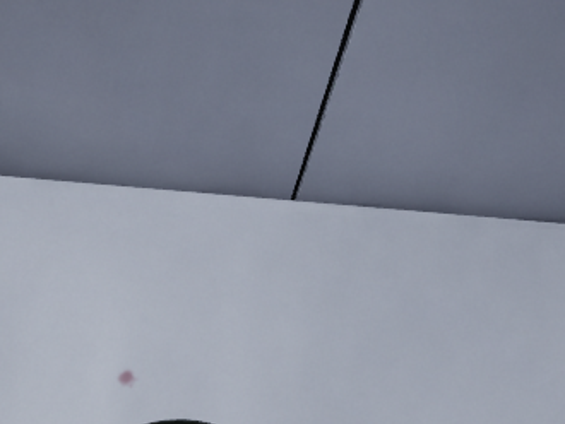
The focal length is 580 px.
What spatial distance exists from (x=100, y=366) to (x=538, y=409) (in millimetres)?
254

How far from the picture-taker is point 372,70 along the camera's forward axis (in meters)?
0.326

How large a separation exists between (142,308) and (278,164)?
0.130 meters

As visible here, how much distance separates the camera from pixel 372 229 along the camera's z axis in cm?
41.3

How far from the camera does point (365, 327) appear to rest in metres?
0.369

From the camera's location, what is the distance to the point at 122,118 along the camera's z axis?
13.87 inches

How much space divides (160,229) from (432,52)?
0.197 meters

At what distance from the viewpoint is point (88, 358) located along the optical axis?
0.328m

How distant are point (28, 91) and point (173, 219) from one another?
0.412 feet

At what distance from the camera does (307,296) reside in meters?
0.375

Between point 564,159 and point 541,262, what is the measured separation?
0.070 m

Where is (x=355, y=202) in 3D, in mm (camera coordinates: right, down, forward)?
(49, -6, 428)

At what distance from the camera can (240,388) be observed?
334 mm

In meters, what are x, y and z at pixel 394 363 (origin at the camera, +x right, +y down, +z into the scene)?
(0.065, 0.091, 0.359)

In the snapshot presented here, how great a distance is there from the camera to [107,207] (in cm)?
39.0

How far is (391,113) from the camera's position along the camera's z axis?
0.354 metres

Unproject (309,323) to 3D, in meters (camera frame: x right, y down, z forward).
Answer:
(0.015, 0.070, 0.364)
